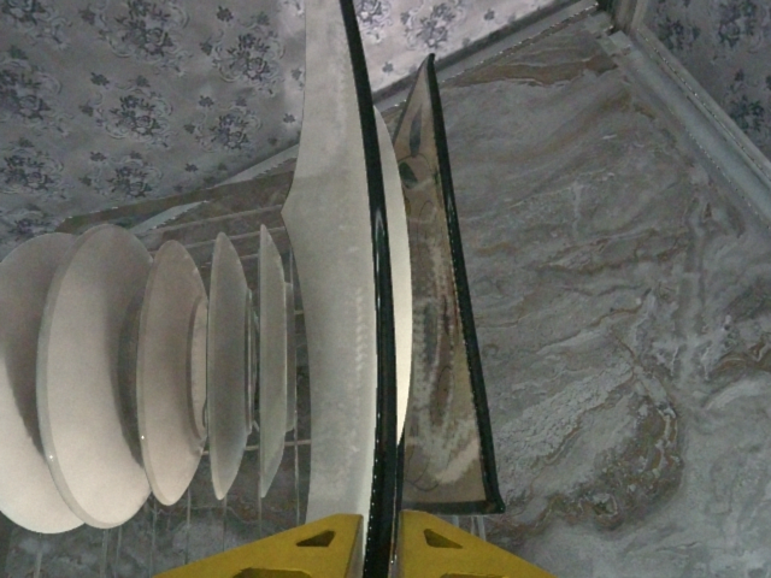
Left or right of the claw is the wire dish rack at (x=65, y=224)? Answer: left
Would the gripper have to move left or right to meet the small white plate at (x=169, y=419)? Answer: left
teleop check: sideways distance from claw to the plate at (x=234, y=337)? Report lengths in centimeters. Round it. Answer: left: 9 cm
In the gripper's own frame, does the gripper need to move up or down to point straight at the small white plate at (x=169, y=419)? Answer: down
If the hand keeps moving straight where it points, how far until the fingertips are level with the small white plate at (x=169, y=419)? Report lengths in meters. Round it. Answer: 0.17 m
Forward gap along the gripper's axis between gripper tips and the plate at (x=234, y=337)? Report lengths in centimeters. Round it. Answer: 19 cm
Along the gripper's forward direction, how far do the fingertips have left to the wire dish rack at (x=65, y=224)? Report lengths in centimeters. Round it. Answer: 32 cm
